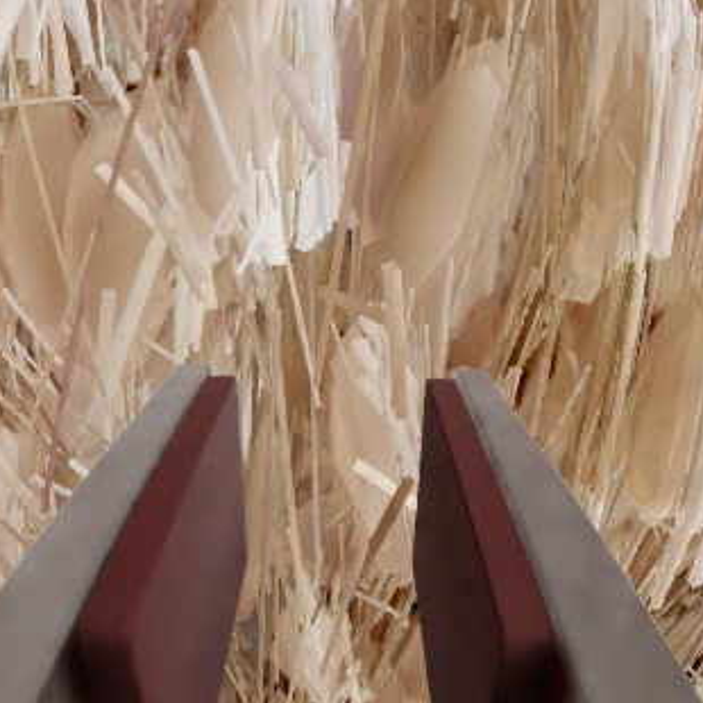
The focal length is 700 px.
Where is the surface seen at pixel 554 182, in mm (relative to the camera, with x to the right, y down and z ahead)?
(29, -26, 98)

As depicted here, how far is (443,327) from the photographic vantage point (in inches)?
3.94

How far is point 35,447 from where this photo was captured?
0.316 ft

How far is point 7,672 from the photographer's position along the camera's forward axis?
0.028m

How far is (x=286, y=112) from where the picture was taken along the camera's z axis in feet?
0.258

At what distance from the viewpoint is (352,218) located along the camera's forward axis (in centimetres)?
9.7

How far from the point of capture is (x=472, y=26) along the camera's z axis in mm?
110

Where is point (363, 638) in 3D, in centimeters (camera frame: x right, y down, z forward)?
(0.3, 5.6, 12.8)

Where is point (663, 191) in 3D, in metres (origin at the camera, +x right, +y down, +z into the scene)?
(0.034, -0.019, 0.072)

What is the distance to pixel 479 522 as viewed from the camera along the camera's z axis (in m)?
0.044

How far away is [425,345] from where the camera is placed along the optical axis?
0.092 metres

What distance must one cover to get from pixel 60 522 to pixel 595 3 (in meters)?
0.119

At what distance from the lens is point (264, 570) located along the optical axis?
0.244 feet
